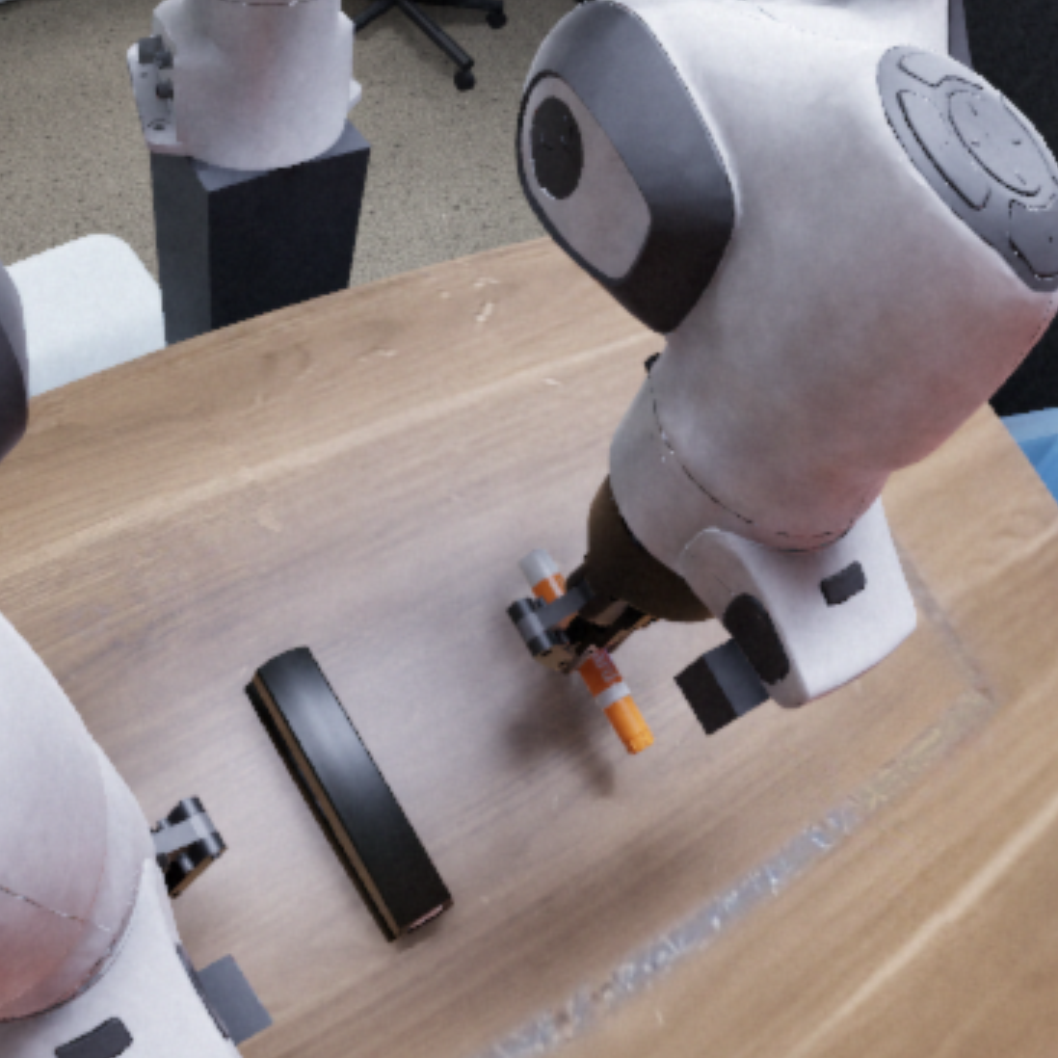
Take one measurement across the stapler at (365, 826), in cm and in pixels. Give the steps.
True size: about 14.6 cm
Edge pixels: (268, 659), (422, 924)
Size in the image = sqrt((422 - 268)^2 + (924 - 659)^2) = 306 px
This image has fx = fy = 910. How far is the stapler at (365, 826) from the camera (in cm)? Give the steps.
Distance = focal length * true size / size in the image = 910 * 14.6 / 306 = 43.4 cm
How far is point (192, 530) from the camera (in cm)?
50.2
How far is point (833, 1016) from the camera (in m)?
0.468
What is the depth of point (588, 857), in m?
0.477
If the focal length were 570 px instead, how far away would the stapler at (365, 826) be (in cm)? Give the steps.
Distance = focal length * true size / size in the image = 570 * 14.6 / 306 = 27.2 cm
